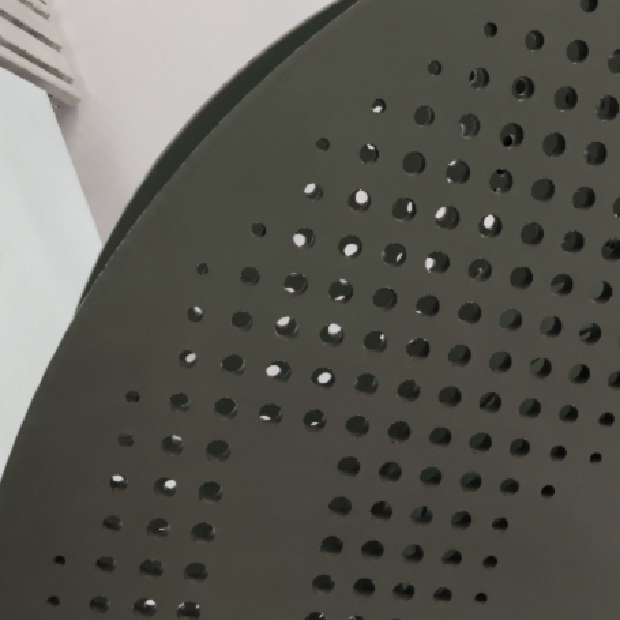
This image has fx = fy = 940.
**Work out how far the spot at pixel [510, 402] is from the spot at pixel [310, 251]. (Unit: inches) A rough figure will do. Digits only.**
1

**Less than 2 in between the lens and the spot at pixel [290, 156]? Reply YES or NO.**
NO.

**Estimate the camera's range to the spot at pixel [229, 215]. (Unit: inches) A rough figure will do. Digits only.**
4

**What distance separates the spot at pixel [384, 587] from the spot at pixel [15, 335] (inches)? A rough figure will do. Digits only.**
19

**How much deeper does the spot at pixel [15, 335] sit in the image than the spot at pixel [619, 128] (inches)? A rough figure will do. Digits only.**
18

